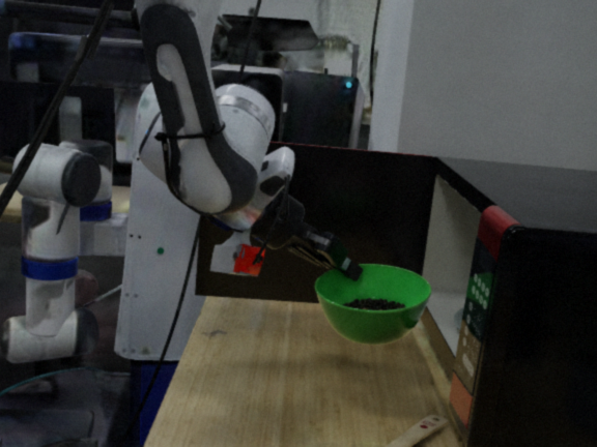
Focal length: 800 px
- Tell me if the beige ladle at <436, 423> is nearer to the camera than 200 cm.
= Yes
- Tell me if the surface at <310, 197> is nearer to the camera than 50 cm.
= No
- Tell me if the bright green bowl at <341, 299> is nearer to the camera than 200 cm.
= Yes
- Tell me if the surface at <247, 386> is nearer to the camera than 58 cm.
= No
